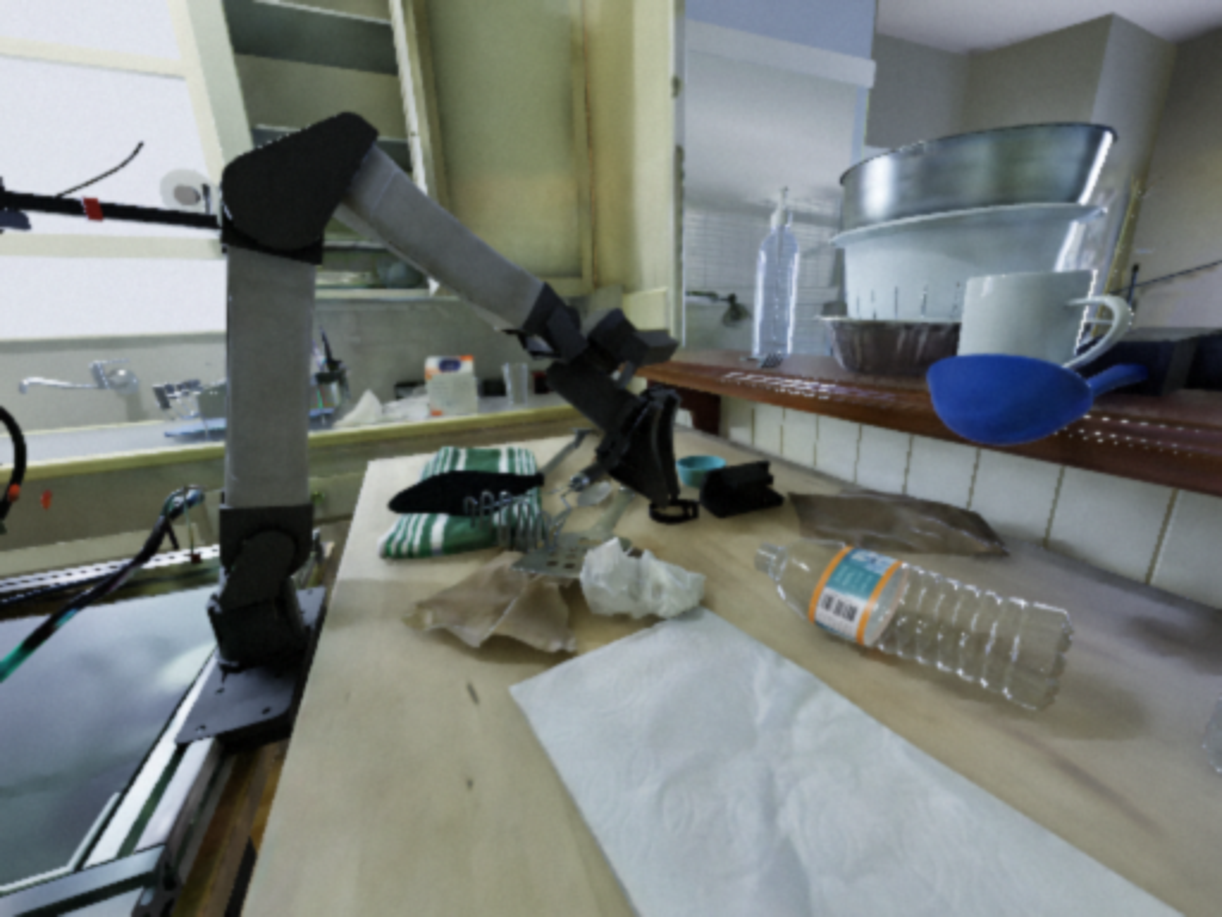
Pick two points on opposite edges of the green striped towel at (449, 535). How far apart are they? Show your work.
Real size ≈ 12.0 cm
Edges: (379, 537), (496, 534)
Size in pixels = sqrt((496 - 379)^2 + (537 - 534)^2) = 117 px
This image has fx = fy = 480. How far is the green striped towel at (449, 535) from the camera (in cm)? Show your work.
Distance from the camera = focal length * real size / size in pixels = 480 * 12.0 / 117 = 49.2 cm
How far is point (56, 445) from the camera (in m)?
1.17
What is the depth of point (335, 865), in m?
0.21
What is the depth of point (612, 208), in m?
1.41
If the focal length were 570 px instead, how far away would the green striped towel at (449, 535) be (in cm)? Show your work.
Distance from the camera = focal length * real size / size in pixels = 570 * 12.0 / 117 = 58.5 cm
